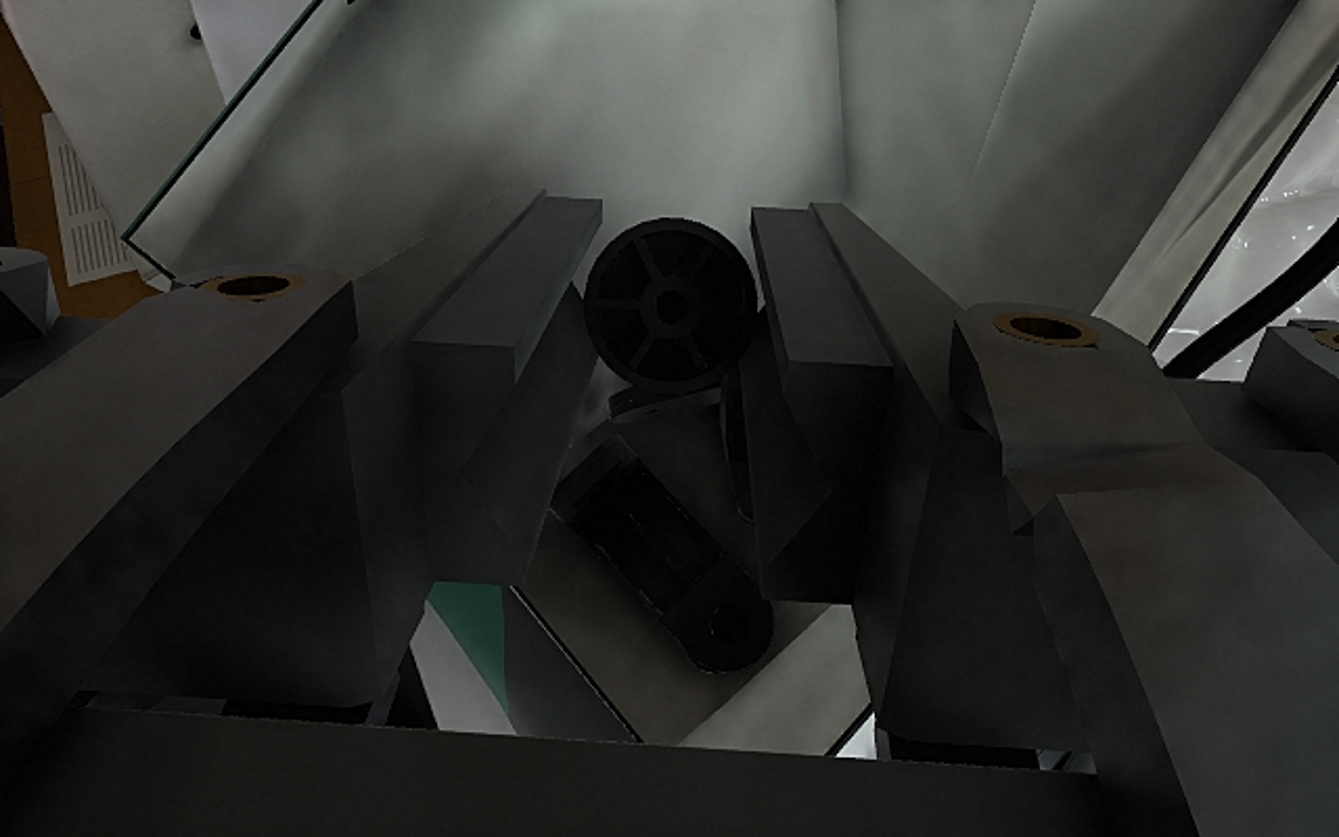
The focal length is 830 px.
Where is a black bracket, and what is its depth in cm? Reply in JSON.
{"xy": [712, 580], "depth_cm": 29.7}
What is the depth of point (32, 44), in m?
0.616
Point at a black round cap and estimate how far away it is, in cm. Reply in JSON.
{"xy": [683, 273], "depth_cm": 11.5}
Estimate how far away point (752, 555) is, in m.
0.315
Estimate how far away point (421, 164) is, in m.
0.194
